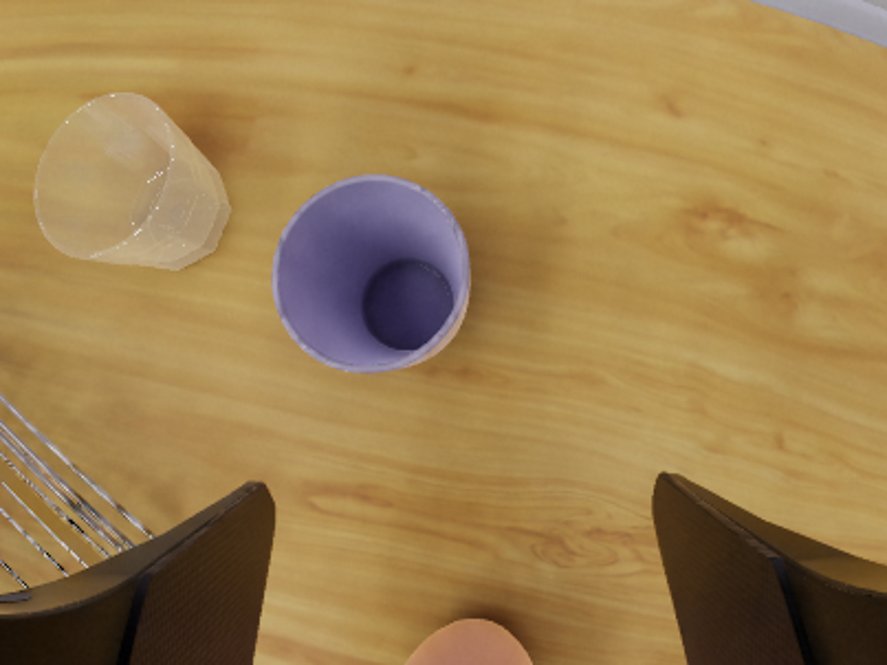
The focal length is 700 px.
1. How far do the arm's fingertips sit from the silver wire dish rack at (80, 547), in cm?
around 22.0 centimeters
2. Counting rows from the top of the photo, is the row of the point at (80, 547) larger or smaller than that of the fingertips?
larger
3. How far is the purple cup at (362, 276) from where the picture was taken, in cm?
around 35.5 centimeters
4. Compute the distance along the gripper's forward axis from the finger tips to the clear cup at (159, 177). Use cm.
around 26.1 centimeters
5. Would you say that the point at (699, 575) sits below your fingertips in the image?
yes
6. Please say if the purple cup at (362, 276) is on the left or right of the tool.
left
